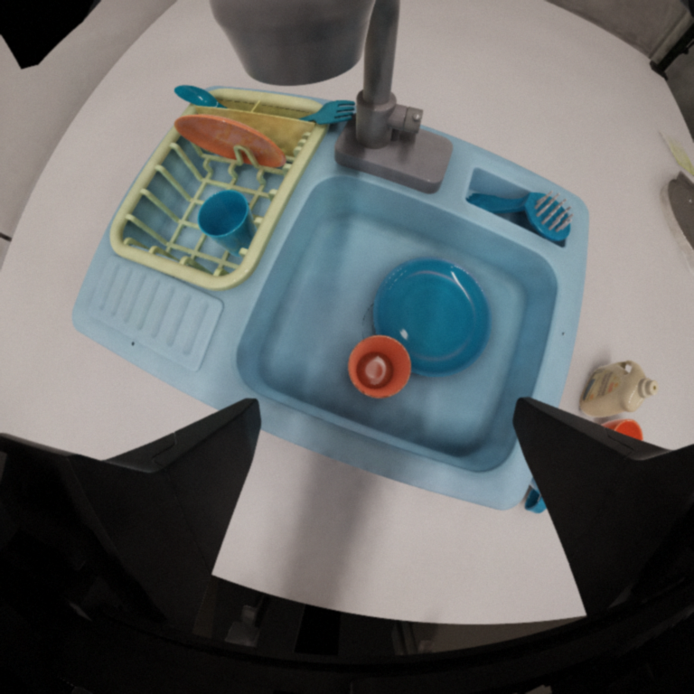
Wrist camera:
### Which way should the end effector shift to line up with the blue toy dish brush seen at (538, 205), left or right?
right

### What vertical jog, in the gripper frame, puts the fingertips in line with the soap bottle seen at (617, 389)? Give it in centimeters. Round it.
down 6 centimeters

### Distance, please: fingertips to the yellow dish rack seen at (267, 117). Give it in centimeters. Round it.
about 26 centimeters

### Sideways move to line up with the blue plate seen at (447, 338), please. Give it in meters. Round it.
right 0.06 meters

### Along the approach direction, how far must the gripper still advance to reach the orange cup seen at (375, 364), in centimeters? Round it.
about 15 centimeters

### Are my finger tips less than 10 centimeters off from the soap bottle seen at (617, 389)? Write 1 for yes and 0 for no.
0

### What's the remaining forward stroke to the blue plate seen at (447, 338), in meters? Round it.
about 0.16 meters

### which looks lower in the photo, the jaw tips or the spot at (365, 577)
the spot at (365, 577)

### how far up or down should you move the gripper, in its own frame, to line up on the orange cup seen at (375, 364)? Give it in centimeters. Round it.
down 4 centimeters

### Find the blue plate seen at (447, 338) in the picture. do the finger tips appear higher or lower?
lower

